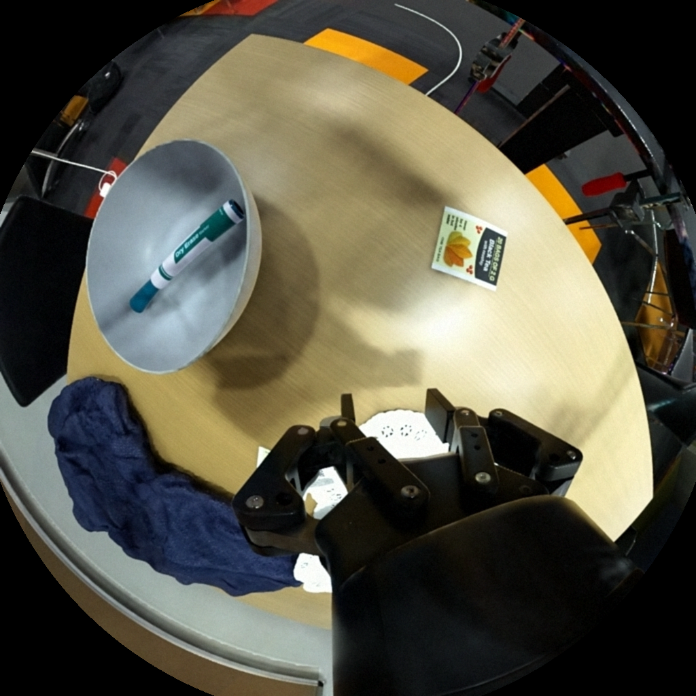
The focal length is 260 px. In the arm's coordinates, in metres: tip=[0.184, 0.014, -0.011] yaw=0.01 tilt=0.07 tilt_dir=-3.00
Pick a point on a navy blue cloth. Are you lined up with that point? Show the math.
Navy blue cloth: pixel (215, 554)
Where the gripper would land: (382, 378)
Error right in the image ≈ -0.203 m
Error up in the image ≈ -0.232 m
Image right, in the arm's axes = (cos(yaw), sin(yaw)) = (cos(0.01), sin(0.01)) = (1.000, 0.010)
Image up, in the arm's axes = (-sin(yaw), cos(yaw)) = (-0.010, 1.000)
Move = error right × image right + error up × image up = -0.203 × (1.000, 0.010) + (-0.232) × (-0.010, 1.000) = (-0.201, -0.234) m
Target = tip + move = (0.184, 0.014) + (-0.201, -0.234) = (-0.017, -0.220) m
Distance to move = √((-0.201)² + (-0.234)²) = 0.308 m
Lined up (within 0.02 m)? 0.308 ≥ 0.02, so no
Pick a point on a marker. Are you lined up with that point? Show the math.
Marker: pixel (175, 264)
Where the gripper would land: (382, 378)
Error right in the image ≈ -0.161 m
Error up in the image ≈ 0.106 m
Image right, in the arm's axes = (cos(yaw), sin(yaw)) = (cos(0.01), sin(0.01)) = (1.000, 0.010)
Image up, in the arm's axes = (-sin(yaw), cos(yaw)) = (-0.010, 1.000)
Move = error right × image right + error up × image up = -0.161 × (1.000, 0.010) + 0.106 × (-0.010, 1.000) = (-0.162, 0.104) m
Target = tip + move = (0.184, 0.014) + (-0.162, 0.104) = (0.022, 0.118) m
Distance to move = √((-0.162)² + 0.104²) = 0.193 m
Lined up (within 0.02 m)? 0.193 ≥ 0.02, so no
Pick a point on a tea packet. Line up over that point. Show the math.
Tea packet: pixel (459, 244)
Where the gripper would land: (382, 378)
Error right in the image ≈ 0.063 m
Error up in the image ≈ 0.112 m
Image right, in the arm's axes = (cos(yaw), sin(yaw)) = (cos(0.01), sin(0.01)) = (1.000, 0.010)
Image up, in the arm's axes = (-sin(yaw), cos(yaw)) = (-0.010, 1.000)
Move = error right × image right + error up × image up = 0.063 × (1.000, 0.010) + 0.112 × (-0.010, 1.000) = (0.062, 0.113) m
Target = tip + move = (0.184, 0.014) + (0.062, 0.113) = (0.246, 0.127) m
Distance to move = √(0.062² + 0.113²) = 0.129 m
Lined up before the move (within 0.02 m)? 0.129 ≥ 0.02, so no
